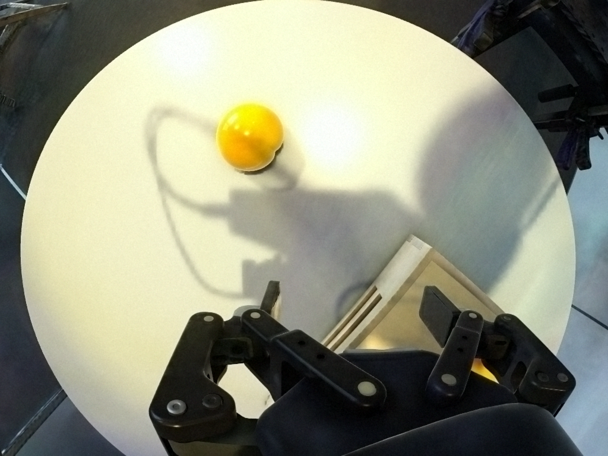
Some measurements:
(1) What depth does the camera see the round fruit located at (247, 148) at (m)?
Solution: 0.209 m
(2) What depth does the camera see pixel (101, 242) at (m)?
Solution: 0.283 m
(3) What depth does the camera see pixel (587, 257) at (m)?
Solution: 0.724 m
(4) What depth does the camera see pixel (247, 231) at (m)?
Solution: 0.276 m
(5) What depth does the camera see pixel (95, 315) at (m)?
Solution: 0.307 m
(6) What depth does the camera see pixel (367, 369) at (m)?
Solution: 0.080 m
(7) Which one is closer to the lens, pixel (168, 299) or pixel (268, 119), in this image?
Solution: pixel (268, 119)
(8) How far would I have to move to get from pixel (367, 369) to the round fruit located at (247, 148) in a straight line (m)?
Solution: 0.182 m
